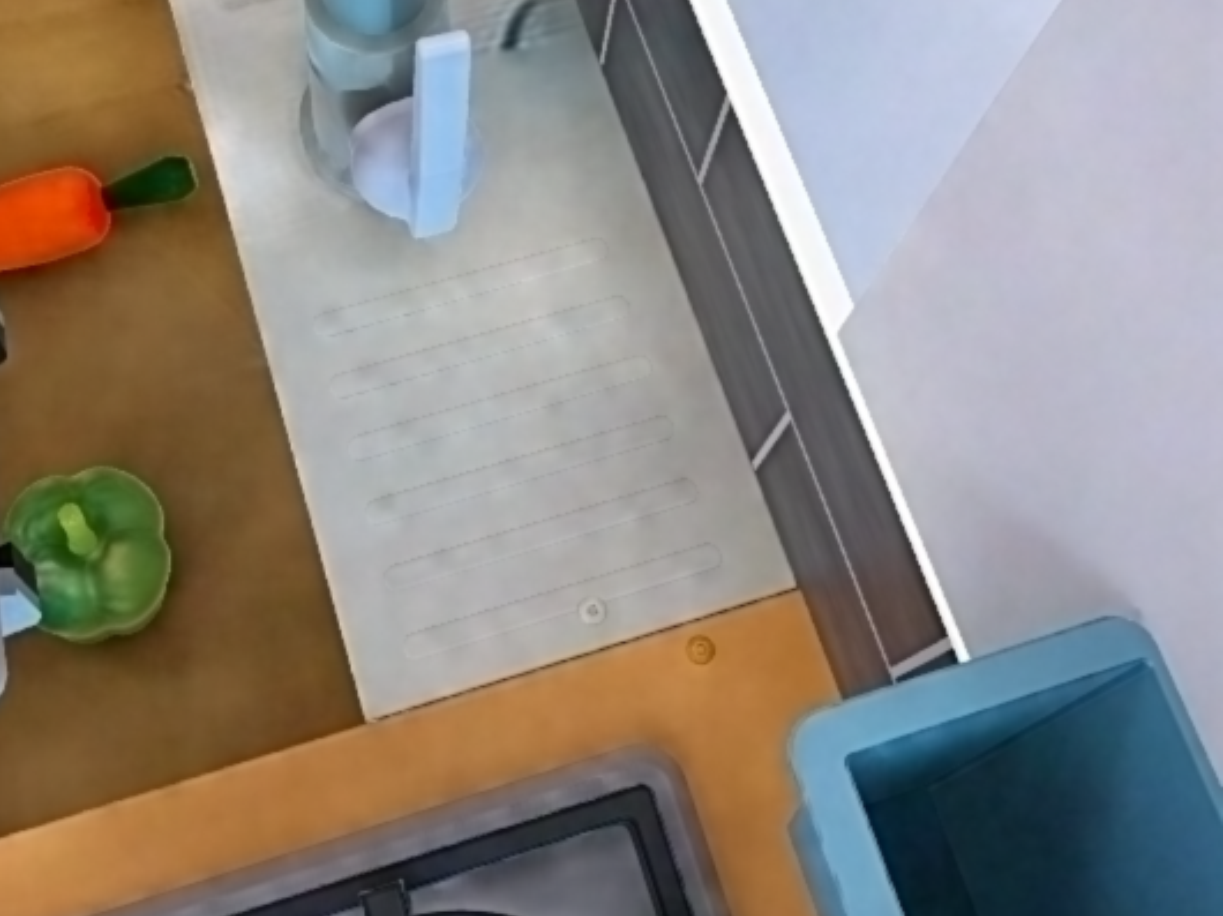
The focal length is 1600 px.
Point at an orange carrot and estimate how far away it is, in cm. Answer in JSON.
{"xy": [33, 231], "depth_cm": 52.8}
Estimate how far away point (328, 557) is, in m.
0.415
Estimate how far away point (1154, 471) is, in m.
0.223
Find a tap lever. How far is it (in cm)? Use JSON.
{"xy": [402, 141], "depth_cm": 38.8}
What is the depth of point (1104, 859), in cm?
26.9
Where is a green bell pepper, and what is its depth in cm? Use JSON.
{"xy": [111, 582], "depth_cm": 45.6}
